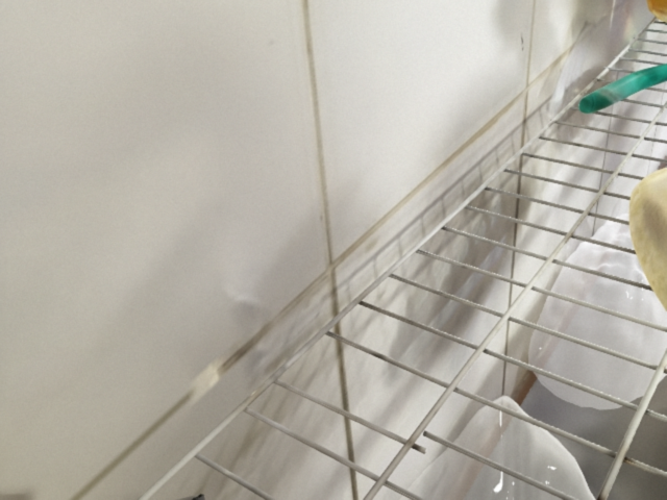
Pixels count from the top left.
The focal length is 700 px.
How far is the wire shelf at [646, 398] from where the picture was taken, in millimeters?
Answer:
about 345 millimeters
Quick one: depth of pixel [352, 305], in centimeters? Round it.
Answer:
about 42 centimeters
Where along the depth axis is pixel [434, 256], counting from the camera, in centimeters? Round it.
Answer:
about 47 centimeters
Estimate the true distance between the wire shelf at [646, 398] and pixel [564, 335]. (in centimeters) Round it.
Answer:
about 6 centimeters
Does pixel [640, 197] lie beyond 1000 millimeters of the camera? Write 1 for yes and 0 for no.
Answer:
0
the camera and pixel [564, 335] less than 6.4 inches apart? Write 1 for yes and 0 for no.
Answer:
0
